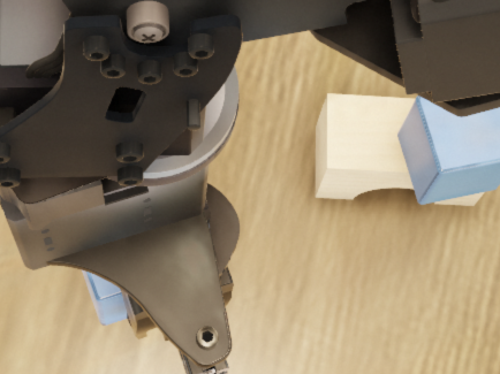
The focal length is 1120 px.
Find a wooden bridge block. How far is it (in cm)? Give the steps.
Pixel: (360, 140)
Endpoints: (364, 192), (365, 95)
Size in the image = √((365 - 364)² + (192 - 95)²) = 97 px
True size ≈ 3.6 cm
Depth = focal length · true size / size in the image = 1120 · 3.6 / 97 = 41.6 cm
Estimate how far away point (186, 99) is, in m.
0.19
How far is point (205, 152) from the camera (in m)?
0.23
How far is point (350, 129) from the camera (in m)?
0.40
